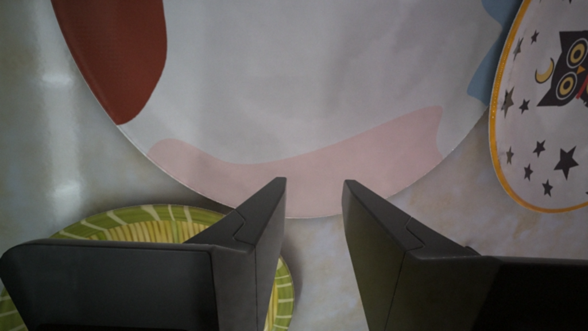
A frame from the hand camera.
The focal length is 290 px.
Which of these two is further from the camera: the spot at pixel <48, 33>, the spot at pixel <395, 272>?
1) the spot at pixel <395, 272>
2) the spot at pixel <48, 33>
2) the spot at pixel <48, 33>
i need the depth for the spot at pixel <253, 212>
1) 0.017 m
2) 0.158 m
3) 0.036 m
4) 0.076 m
4) 0.076 m
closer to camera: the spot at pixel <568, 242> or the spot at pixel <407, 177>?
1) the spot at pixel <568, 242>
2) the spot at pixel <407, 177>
2) the spot at pixel <407, 177>
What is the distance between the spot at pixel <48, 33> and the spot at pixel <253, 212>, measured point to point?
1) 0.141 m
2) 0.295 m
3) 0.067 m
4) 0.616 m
1) 0.141 m
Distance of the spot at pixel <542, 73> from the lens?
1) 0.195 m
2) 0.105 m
1) 0.195 m
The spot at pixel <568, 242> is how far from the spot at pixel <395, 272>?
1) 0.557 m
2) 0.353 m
2) 0.353 m
